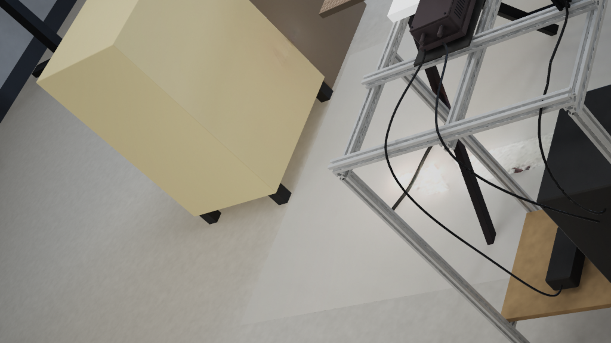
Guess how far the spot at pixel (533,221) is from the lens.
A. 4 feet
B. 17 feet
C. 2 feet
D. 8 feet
D
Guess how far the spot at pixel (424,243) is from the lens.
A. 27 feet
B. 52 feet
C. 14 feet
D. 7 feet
D
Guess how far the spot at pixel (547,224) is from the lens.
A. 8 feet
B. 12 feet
A
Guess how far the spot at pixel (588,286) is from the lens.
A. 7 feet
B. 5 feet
A
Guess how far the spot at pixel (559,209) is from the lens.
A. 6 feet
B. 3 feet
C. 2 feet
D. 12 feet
A
